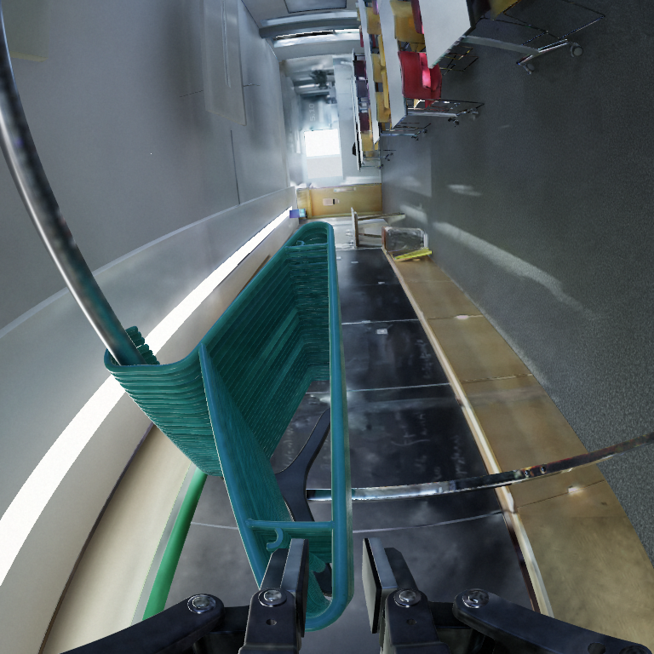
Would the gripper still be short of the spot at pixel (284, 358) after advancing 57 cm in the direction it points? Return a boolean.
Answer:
false
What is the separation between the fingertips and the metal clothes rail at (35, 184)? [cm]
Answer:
28.8 cm in a straight line.
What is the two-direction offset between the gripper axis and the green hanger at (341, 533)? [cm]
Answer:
Move 0.4 cm right and 1.4 cm down.
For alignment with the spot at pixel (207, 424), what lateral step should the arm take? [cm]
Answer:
Maybe 12.9 cm left.
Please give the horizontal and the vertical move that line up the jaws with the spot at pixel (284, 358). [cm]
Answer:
Roughly 6.0 cm left and 8.9 cm up.
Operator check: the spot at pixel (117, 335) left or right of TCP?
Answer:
Left!
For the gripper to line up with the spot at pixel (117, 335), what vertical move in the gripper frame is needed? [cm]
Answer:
Around 10.2 cm up, I think.
